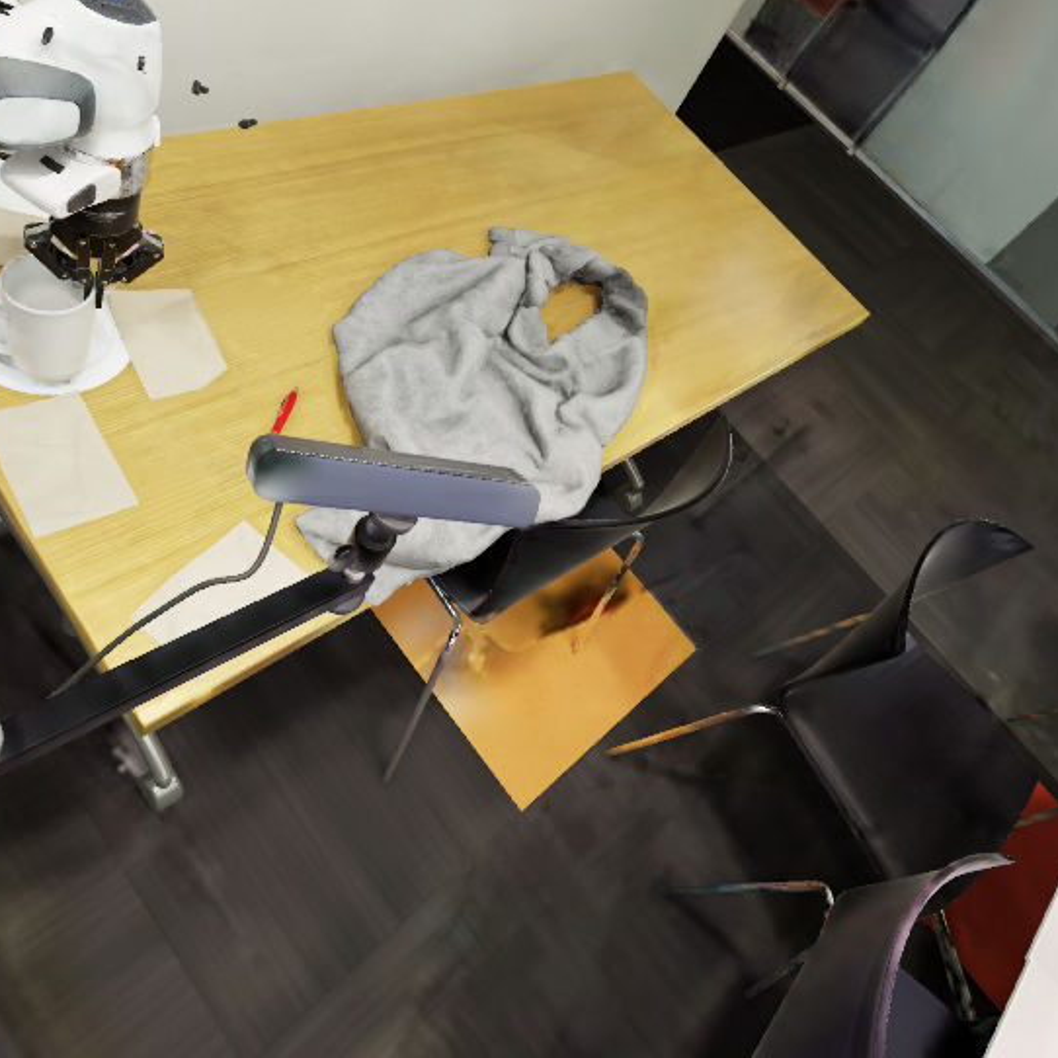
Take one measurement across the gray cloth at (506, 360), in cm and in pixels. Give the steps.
Physical size ~ 41.8 cm
Opposite edges: (361, 293), (628, 417)
Apparent size = sqrt((628 - 361)**2 + (417 - 293)**2) = 294 px
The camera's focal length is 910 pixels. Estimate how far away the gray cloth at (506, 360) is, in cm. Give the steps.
Depth = focal length * physical size / apparent size = 910 * 41.8 / 294 = 129.4 cm
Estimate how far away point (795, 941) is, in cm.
185.0
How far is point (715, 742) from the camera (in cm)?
204.4
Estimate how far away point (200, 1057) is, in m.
1.363
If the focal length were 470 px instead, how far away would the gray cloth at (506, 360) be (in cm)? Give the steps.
Depth = focal length * physical size / apparent size = 470 * 41.8 / 294 = 66.8 cm
